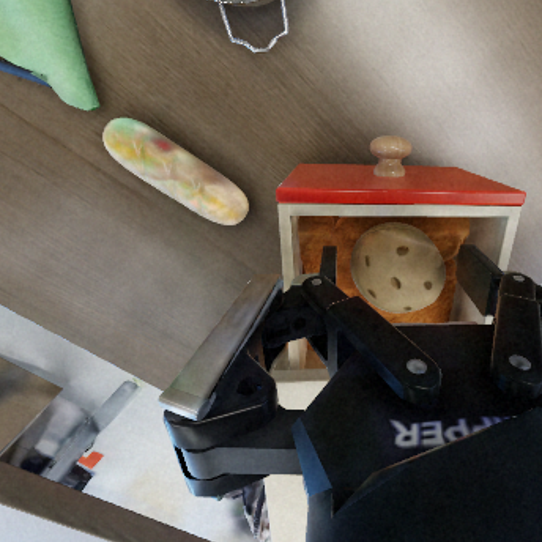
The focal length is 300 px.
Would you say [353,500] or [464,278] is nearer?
[353,500]

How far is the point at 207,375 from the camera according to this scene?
8.0 centimetres

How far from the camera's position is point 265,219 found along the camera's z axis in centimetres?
24.4

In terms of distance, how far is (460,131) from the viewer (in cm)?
17.6

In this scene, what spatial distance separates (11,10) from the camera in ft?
0.67

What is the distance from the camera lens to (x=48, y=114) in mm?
245

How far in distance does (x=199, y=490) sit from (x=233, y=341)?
0.113 ft

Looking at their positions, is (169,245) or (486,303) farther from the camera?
(169,245)

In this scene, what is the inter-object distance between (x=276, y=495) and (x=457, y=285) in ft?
0.58

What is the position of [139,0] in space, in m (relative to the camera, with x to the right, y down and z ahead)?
(-0.069, -0.166, 0.198)

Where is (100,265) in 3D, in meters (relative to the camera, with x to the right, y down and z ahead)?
(-0.120, -0.010, 0.295)

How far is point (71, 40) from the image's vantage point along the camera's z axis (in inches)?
8.35

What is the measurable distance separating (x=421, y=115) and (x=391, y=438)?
0.675 ft

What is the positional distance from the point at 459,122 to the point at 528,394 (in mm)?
196

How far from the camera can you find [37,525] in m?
0.22

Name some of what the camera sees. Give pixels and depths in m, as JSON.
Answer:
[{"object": "wooden box", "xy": [388, 177], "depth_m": 0.147}, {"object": "toy loaf", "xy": [148, 147], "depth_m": 0.216}]

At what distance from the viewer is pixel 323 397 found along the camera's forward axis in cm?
7.5

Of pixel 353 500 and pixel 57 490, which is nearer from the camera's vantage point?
pixel 353 500
